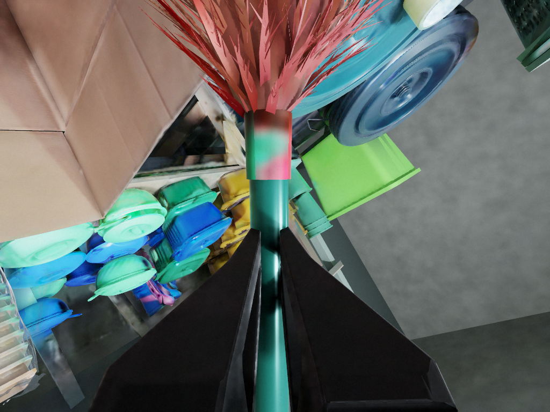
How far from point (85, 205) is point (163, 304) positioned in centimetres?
80.7

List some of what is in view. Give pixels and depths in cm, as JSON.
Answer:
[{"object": "blue food container", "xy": [182, 230], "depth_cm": 92.1}, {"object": "duster", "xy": [301, 37], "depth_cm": 9.0}, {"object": "mint lidded bowl", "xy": [120, 235], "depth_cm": 83.7}]

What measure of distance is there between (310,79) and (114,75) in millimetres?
504

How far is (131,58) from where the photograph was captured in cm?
44.9

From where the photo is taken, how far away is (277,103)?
97mm

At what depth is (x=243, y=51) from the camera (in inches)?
3.53

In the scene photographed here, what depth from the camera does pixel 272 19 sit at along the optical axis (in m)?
0.085

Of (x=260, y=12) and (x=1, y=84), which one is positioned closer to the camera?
(x=260, y=12)

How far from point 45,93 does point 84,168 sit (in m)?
0.215

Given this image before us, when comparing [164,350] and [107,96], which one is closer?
[164,350]

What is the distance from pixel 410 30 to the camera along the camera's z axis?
0.598 meters

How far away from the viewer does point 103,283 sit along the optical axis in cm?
90.1

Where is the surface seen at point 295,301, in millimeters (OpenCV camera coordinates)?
(5, 22, 65)

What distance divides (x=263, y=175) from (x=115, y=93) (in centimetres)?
50.9

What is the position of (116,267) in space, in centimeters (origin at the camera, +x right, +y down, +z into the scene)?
(-50.5, 19.6, 91.7)

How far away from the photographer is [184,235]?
0.917m

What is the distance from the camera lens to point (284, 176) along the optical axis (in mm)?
103

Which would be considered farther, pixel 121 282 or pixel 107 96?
pixel 121 282
